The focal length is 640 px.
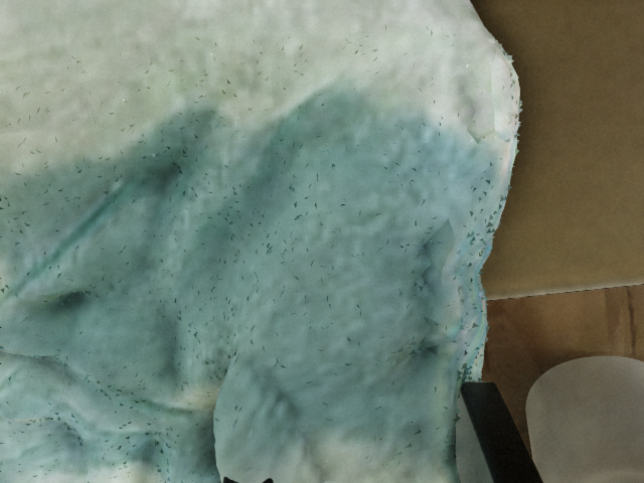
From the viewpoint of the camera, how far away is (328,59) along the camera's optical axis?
0.10m

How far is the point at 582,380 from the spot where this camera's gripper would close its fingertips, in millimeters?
939

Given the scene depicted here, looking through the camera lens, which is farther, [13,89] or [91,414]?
[91,414]

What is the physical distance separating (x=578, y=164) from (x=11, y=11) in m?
0.10

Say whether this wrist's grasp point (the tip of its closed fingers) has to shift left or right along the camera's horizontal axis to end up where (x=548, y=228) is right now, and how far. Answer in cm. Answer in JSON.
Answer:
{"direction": "right", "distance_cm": 3.7}

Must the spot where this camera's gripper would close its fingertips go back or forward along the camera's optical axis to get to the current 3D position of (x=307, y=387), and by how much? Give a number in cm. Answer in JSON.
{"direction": "back", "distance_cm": 2.2}

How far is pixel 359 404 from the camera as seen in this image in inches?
3.88

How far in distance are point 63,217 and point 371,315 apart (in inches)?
2.10

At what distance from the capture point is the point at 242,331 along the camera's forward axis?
4.11 inches

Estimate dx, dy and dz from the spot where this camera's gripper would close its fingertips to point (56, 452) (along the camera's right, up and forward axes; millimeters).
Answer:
(-62, -5, 5)

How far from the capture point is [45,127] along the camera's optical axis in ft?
0.31

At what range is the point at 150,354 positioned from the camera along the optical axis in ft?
0.38

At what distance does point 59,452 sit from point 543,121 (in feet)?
0.37

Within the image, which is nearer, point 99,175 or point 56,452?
point 99,175

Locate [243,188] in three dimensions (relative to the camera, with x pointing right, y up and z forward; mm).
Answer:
(-13, 9, 107)

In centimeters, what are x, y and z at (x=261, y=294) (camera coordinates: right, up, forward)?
(-1.0, -0.9, 10.3)

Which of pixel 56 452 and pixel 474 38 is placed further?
pixel 56 452

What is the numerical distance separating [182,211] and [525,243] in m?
0.07

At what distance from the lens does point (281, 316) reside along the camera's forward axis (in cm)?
10.1

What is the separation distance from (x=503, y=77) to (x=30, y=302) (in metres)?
0.08

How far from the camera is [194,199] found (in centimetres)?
10.8

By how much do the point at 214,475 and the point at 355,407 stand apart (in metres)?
0.04

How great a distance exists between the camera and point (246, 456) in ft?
0.31

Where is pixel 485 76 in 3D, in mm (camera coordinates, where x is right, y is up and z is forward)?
(25, 25, 97)

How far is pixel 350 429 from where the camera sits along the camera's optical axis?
99mm
